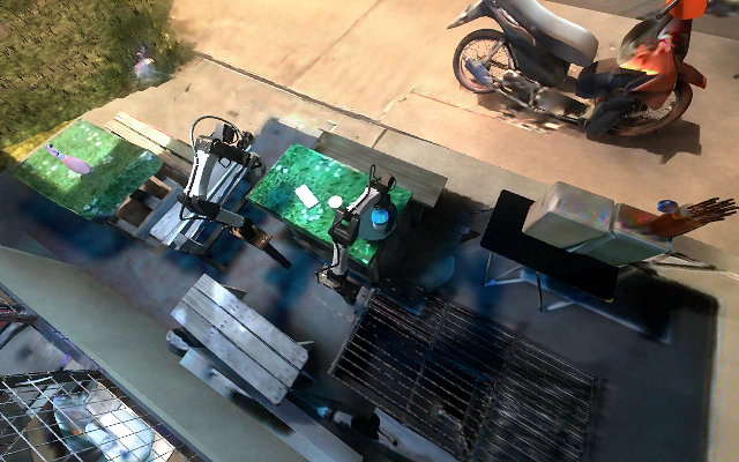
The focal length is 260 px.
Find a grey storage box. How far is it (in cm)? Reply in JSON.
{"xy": [604, 225], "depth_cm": 123.2}
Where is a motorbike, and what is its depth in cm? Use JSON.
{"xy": [523, 25], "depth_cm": 189.2}
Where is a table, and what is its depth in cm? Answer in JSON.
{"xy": [111, 157], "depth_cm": 166.0}
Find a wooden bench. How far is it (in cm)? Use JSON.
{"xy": [209, 323], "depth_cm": 143.7}
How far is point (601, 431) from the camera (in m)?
1.485
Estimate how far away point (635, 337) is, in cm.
168.6
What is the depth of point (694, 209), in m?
1.060
